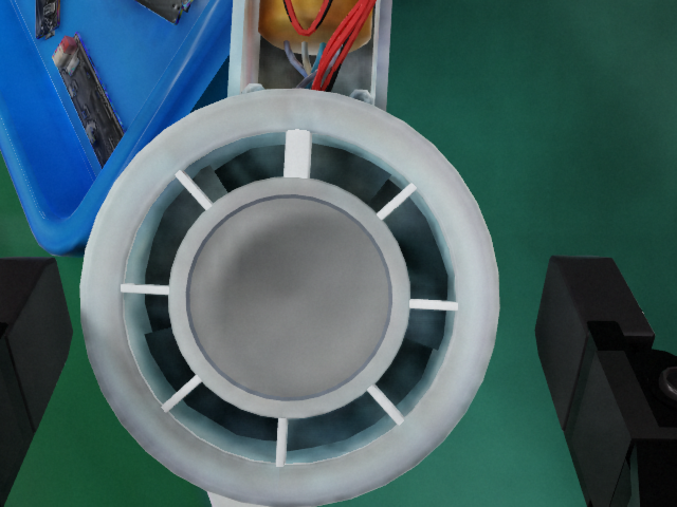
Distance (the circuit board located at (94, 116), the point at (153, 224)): 26.9 cm
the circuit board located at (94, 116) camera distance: 36.3 cm
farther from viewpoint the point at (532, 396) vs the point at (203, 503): the point at (203, 503)
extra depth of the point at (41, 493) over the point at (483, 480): 17.8 cm
